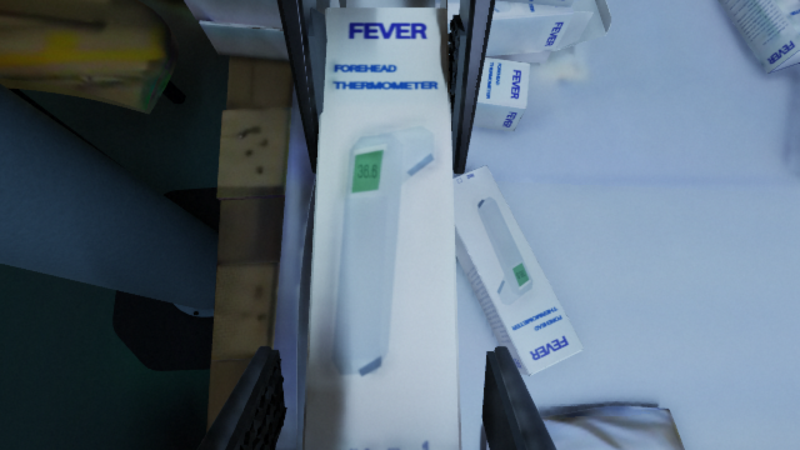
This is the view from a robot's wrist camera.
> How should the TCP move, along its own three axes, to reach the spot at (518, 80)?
10.6 cm right, 8.2 cm up and 28.7 cm forward.
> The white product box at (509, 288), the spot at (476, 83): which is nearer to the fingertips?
The spot at (476, 83).
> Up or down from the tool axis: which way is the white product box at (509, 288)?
Down.
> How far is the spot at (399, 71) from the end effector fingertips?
10.5 cm.
